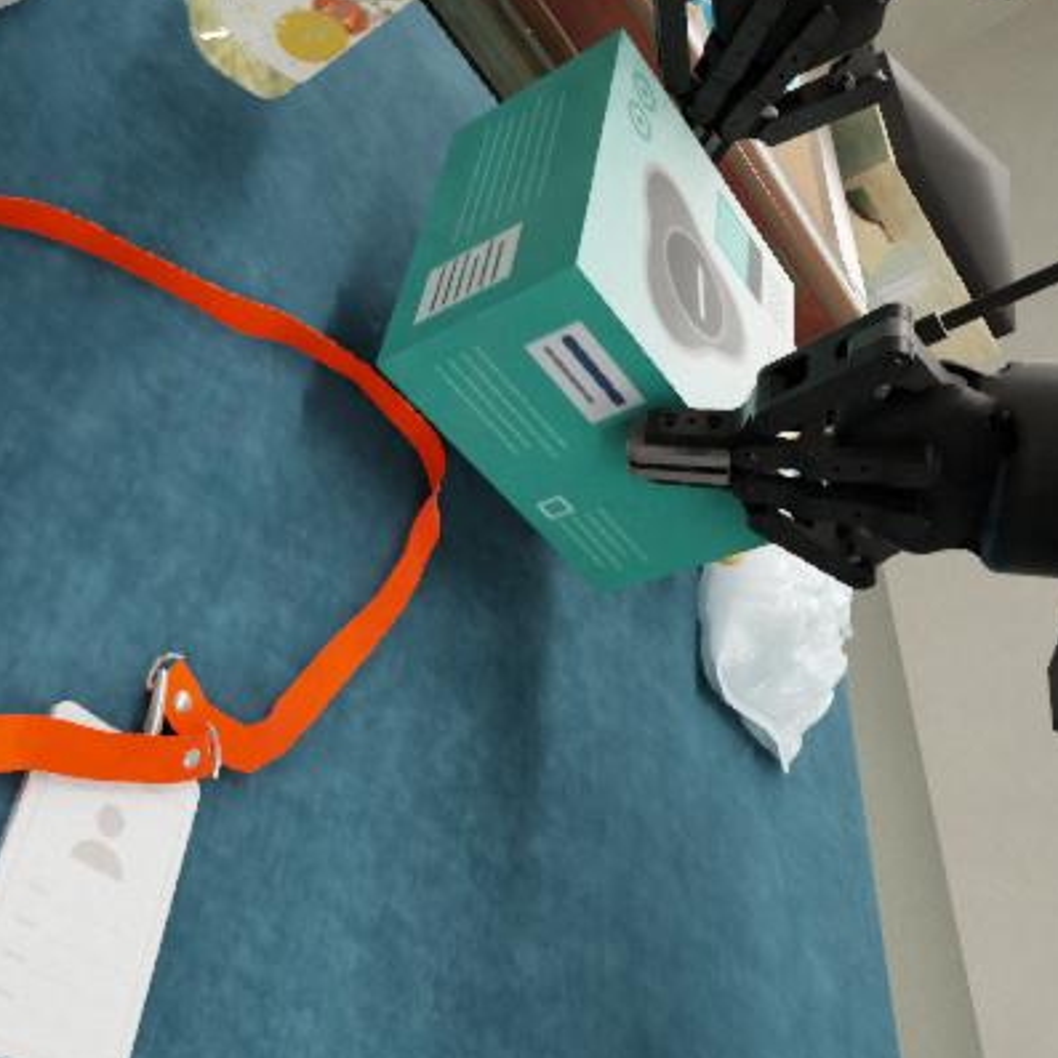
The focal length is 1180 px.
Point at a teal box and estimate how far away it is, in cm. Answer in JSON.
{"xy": [536, 307], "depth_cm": 42.1}
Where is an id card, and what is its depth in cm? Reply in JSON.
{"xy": [97, 915], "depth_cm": 32.1}
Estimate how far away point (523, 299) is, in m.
0.420
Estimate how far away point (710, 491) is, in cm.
47.6
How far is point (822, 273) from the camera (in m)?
1.348
